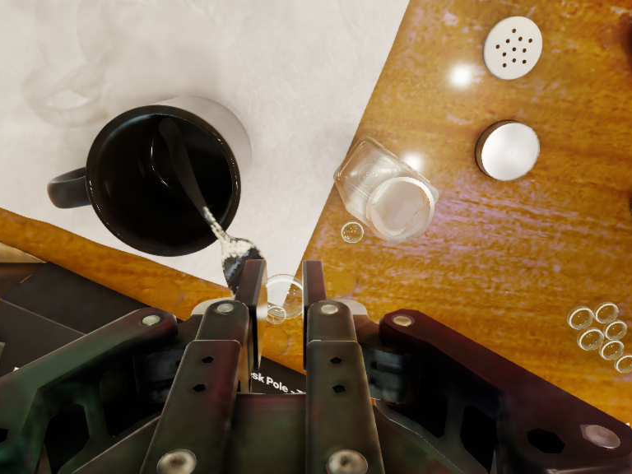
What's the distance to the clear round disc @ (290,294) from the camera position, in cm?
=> 16.4
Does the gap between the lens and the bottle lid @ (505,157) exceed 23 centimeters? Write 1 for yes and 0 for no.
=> 1
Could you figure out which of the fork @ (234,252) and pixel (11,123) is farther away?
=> pixel (11,123)
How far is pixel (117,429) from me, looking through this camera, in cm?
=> 11.1
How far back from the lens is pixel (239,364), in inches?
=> 3.9
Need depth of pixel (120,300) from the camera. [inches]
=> 14.2
